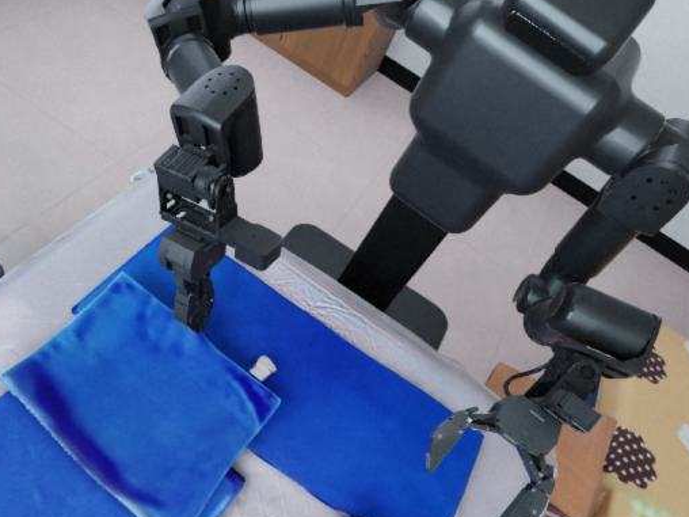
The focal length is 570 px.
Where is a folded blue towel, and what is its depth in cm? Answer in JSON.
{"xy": [175, 418], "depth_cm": 84.8}
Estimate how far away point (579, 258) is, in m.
0.953
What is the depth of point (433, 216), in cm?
103.1
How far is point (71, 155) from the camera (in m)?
2.103
